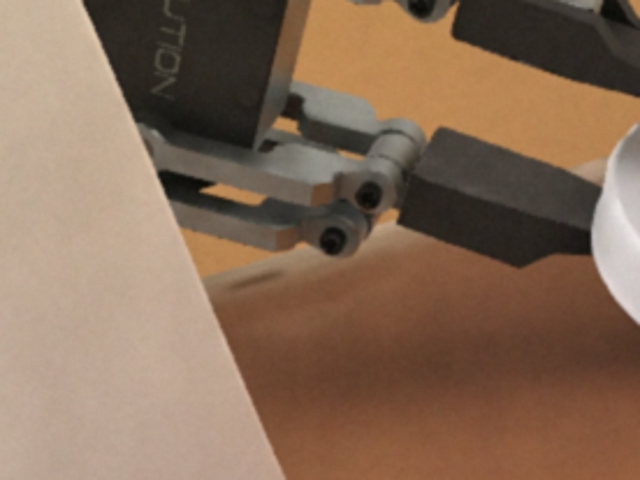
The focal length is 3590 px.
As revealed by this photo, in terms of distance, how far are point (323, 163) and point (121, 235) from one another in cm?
18.8

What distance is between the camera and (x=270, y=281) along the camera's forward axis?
2.533 feet

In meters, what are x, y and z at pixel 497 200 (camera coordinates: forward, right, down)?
(0.687, 0.034, -0.008)

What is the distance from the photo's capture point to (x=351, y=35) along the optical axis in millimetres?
1022

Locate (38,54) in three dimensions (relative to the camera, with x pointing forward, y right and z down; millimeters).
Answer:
(488, -38, -25)

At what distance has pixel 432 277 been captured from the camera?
75.5 cm

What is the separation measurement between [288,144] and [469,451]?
7.0 cm

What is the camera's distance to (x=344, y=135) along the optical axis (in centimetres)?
70.8

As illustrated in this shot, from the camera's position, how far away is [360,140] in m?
0.707

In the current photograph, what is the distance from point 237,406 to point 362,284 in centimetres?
20.6

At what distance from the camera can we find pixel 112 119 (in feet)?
1.713

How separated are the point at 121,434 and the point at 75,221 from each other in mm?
30

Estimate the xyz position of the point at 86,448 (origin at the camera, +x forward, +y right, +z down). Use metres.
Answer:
(0.452, -0.029, 0.026)

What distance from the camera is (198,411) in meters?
0.526

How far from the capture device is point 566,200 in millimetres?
693

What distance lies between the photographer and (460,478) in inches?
27.40
